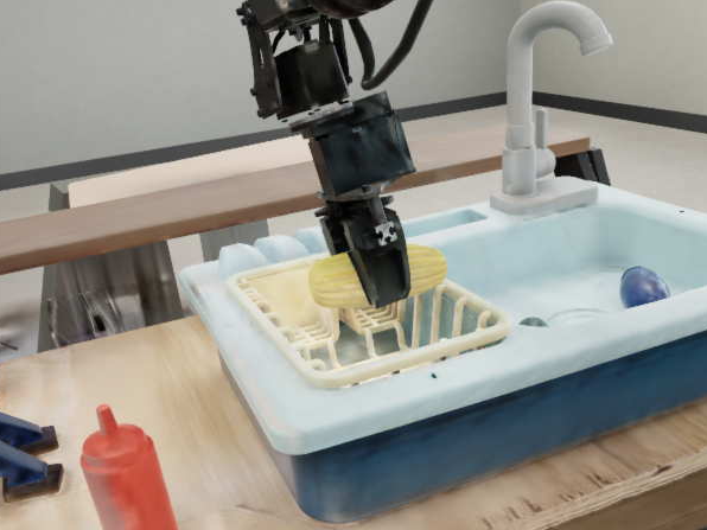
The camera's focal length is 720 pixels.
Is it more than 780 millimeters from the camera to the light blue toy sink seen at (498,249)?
No
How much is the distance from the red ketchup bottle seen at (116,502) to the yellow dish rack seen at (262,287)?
211 millimeters
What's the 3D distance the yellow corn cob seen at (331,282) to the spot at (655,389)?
216 millimeters
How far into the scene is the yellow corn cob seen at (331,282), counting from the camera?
416 millimeters
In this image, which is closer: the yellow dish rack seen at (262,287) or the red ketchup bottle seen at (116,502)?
The red ketchup bottle
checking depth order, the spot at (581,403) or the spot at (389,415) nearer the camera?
The spot at (389,415)
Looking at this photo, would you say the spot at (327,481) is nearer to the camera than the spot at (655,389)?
Yes
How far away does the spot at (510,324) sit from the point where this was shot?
413 millimeters
